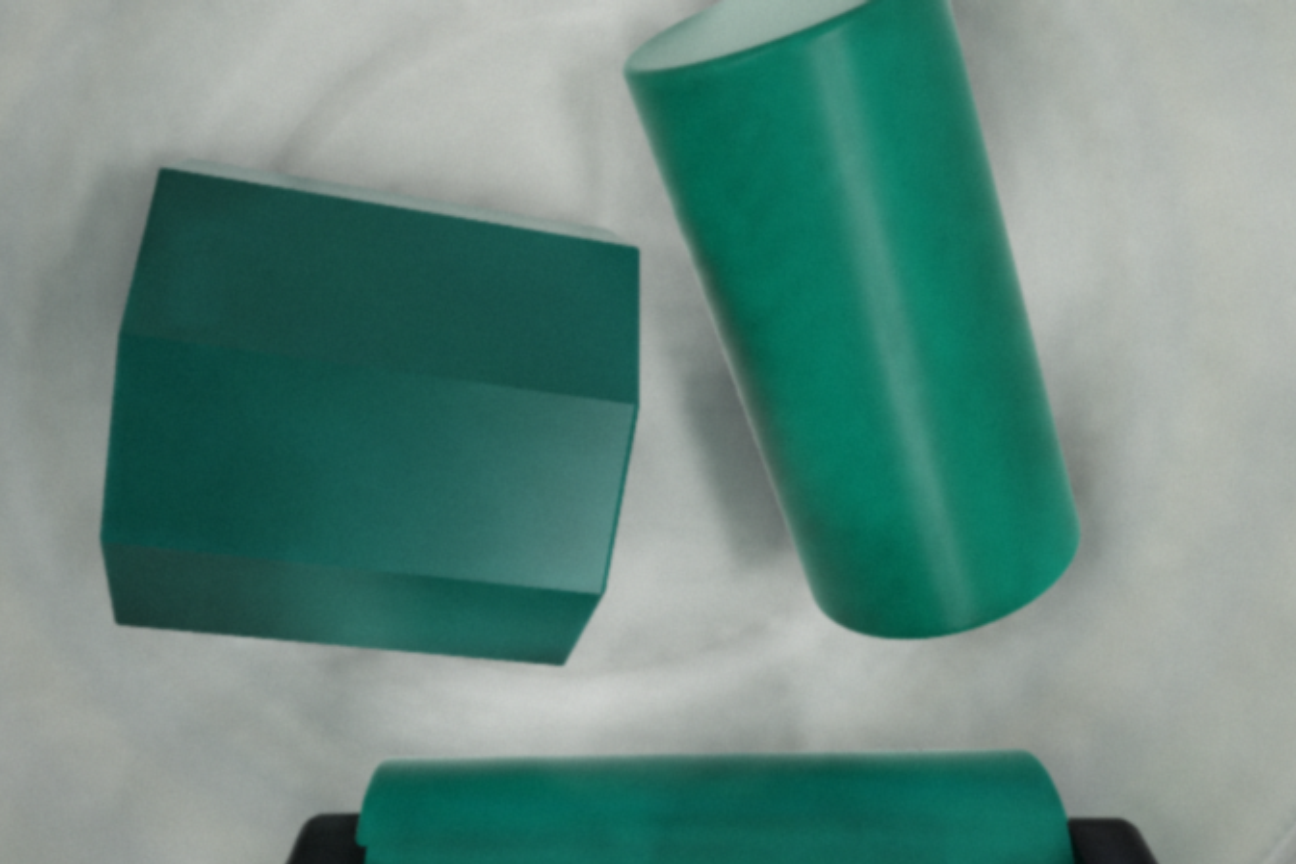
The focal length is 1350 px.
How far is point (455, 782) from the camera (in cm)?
11.8
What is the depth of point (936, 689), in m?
0.162
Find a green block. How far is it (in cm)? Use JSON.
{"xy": [480, 482], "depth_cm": 10.8}
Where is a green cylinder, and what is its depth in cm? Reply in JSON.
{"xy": [829, 210], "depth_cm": 11.3}
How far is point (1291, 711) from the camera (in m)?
0.127
